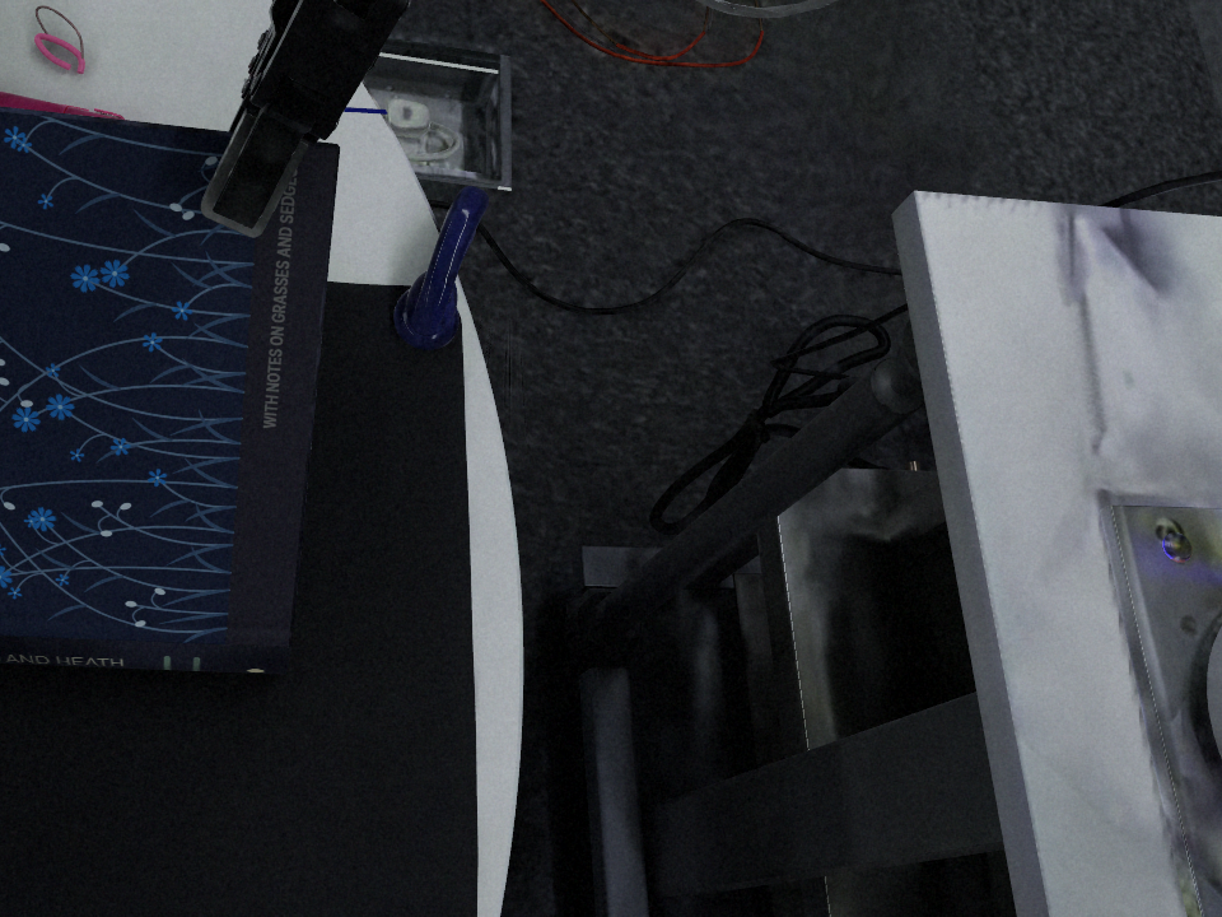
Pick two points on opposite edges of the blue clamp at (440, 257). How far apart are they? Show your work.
Physical size ≈ 8.3 cm
Opposite edges: (418, 348), (457, 193)
Apparent size = √((457 - 418)² + (348 - 193)²) = 160 px
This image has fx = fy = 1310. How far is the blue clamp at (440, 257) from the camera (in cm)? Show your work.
Depth = focal length · physical size / apparent size = 1310 · 8.3 / 160 = 68.0 cm
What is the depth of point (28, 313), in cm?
46.6
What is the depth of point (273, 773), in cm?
57.0
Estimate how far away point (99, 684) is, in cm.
56.9
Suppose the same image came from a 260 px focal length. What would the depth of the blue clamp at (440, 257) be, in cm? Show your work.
Depth = focal length · physical size / apparent size = 260 · 8.3 / 160 = 13.5 cm
